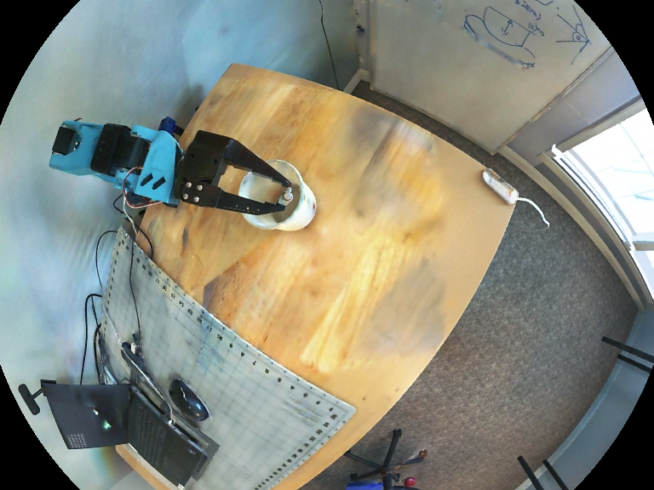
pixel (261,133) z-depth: 36.3 cm
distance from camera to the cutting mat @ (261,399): 35.7 cm
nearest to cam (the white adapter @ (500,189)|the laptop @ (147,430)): the white adapter
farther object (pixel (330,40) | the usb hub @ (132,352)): pixel (330,40)
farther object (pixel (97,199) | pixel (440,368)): pixel (440,368)
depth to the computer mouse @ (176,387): 36.1 cm
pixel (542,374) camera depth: 99.2 cm
